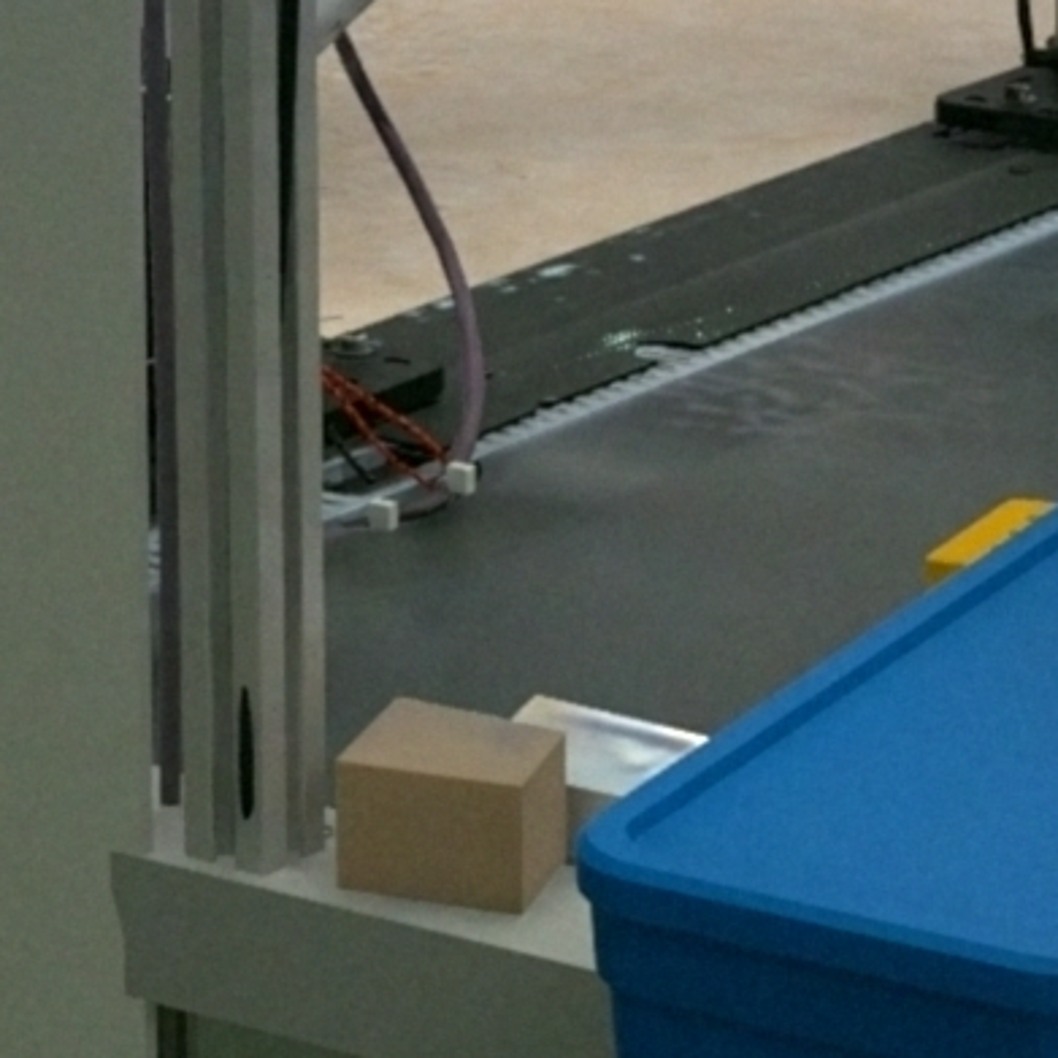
depth of the light brown box at 469,845 (meters) = 1.9
